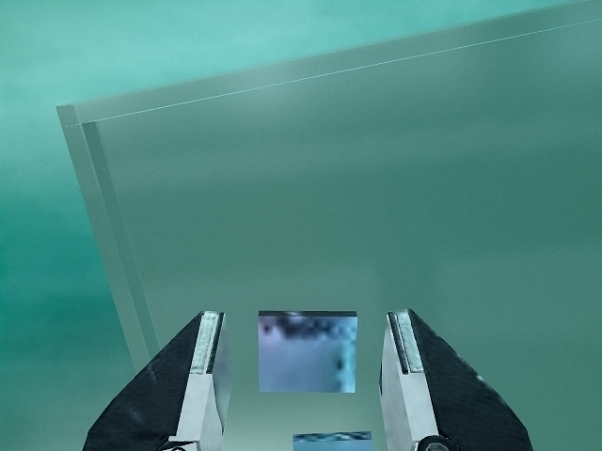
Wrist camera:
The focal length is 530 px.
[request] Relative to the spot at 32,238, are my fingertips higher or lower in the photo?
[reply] The fingertips are lower in the photo.
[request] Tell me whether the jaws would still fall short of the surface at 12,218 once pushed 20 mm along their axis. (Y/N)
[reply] Y
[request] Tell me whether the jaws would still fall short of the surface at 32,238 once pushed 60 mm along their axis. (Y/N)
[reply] N
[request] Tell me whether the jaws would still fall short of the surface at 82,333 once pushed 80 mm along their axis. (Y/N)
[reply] N
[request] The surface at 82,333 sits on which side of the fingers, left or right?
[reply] The surface at 82,333? left.
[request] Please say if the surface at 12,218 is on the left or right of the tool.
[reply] Confirmed: left.
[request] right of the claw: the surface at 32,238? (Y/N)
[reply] N
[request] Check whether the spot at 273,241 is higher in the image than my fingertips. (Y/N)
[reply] Y.
